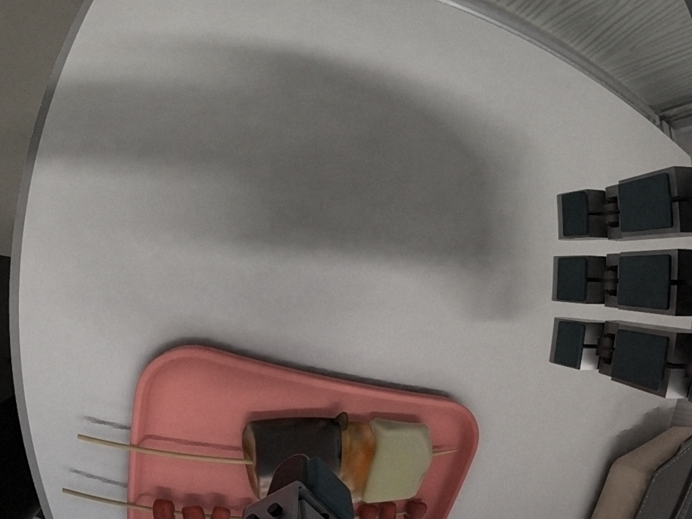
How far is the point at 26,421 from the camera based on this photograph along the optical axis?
0.157 metres

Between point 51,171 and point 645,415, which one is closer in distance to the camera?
point 51,171

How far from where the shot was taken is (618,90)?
0.291 metres

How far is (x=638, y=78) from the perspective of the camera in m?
0.305

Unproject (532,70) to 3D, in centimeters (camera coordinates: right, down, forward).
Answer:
(15.5, -15.6, 23.3)

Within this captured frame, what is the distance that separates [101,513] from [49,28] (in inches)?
56.59

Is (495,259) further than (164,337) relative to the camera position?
Yes

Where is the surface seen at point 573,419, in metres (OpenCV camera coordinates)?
(0.199, 0.140, 0.240)

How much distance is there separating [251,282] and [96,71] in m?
0.172

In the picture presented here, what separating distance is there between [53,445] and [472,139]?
349mm

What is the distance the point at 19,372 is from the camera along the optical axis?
15.9 centimetres

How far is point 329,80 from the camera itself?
19.4 cm

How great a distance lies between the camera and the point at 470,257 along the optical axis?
0.213 m

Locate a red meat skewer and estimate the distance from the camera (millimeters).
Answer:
(164, 511), 147 millimeters

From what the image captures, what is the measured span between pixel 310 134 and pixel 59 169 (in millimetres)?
157

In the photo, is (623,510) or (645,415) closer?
(623,510)

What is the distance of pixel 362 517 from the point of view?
0.184 m

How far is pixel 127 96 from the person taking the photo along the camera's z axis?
6.54 inches
